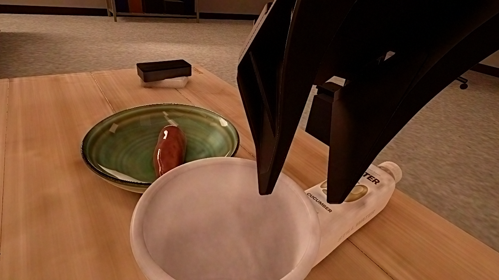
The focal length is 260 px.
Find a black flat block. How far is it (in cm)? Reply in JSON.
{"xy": [161, 67], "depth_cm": 60.8}
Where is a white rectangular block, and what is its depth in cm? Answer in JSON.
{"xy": [181, 82], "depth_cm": 62.6}
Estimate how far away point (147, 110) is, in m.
0.42
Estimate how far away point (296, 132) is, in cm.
51.0
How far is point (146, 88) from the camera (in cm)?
61.2
